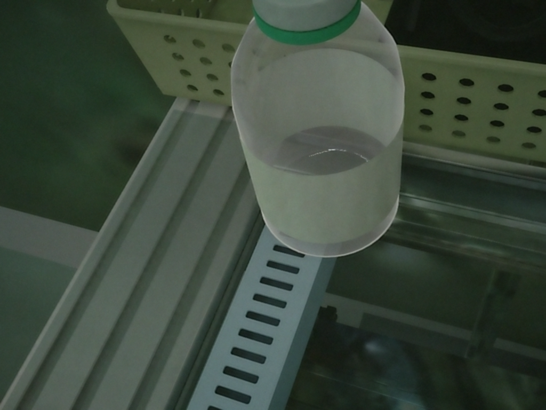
* **the spot at pixel (420,63) z-depth:** 329mm.
* **the plastic bottle at (342,148) z-depth:** 269mm.
* **the spot at pixel (417,5) z-depth:** 370mm.
* **the spot at pixel (120,18) z-depth:** 383mm.
* **the spot at pixel (530,143) z-depth:** 374mm.
